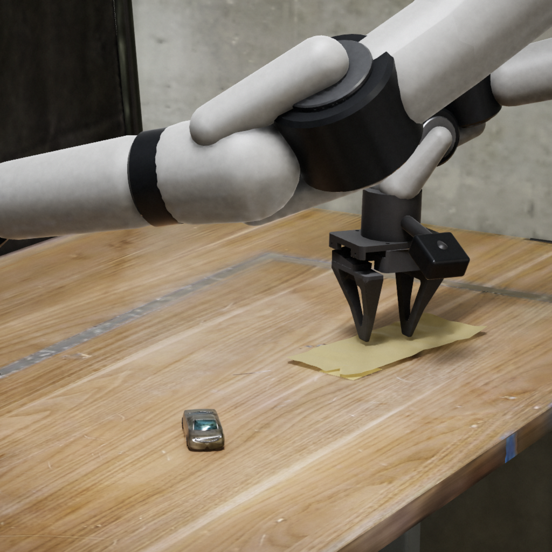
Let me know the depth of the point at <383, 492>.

Around 1.66 m

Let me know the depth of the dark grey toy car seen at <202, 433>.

Around 1.75 m

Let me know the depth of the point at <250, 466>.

Around 1.72 m

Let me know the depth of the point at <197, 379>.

Around 1.93 m

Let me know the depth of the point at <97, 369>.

Around 1.96 m

